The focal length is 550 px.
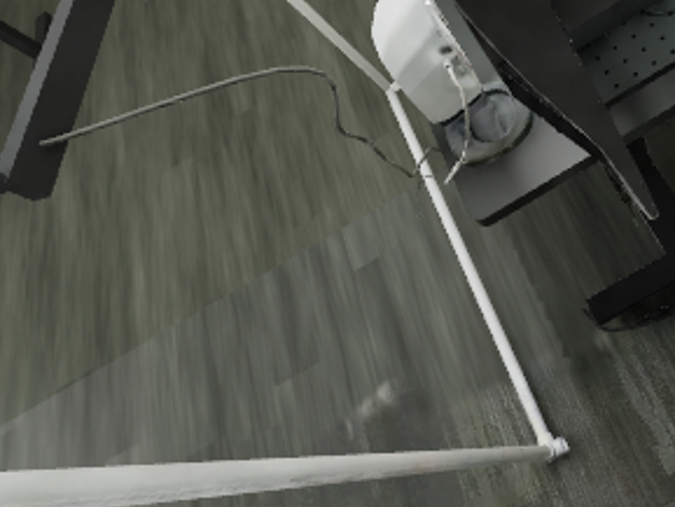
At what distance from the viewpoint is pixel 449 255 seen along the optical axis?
5.574 ft

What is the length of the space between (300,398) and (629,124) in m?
1.495

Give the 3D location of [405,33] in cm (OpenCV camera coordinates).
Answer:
(7.4, -21.3, 53.8)

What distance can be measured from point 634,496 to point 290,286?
4.266ft

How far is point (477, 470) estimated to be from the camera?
141.9 cm

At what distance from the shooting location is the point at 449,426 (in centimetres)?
151.2

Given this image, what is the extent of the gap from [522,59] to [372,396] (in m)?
1.638

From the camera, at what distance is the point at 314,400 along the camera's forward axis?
1.831 metres

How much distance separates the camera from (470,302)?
159.7cm

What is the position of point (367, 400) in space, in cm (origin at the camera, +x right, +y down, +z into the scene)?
(12.8, 43.5, 170.9)

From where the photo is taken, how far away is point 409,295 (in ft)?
5.714

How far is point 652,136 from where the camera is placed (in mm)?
1388

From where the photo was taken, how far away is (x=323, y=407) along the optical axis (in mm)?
1800

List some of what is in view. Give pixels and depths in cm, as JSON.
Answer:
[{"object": "white angular gadget", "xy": [451, 94], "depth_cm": 58.9}]
